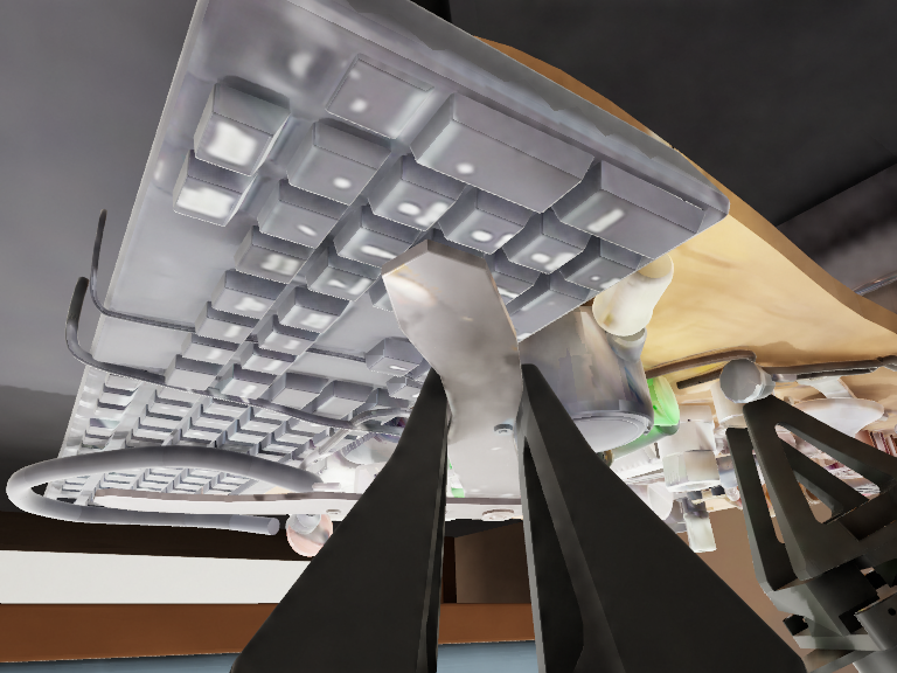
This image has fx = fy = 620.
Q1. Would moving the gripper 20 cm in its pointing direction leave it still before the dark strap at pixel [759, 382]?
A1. Nope

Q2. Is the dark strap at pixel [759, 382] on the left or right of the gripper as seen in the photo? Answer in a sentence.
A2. The dark strap at pixel [759, 382] lies to the gripper's right.

